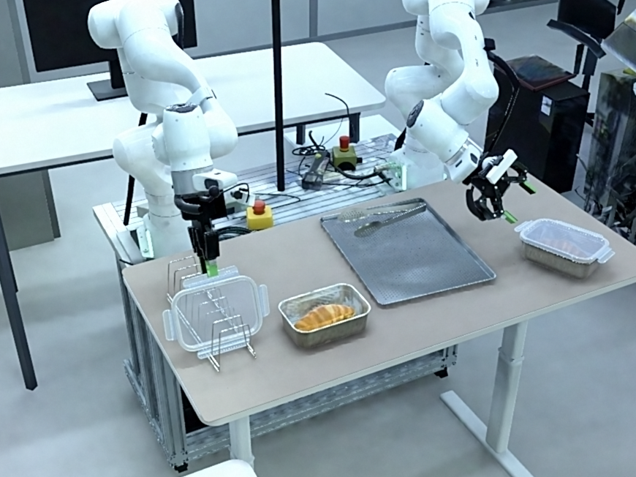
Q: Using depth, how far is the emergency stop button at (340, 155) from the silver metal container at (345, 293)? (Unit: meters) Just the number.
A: 0.91
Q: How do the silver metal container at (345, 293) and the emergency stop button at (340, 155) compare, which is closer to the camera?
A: silver metal container
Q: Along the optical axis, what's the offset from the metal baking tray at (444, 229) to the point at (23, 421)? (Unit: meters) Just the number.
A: 0.55
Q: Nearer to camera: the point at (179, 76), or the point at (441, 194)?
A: point at (179, 76)
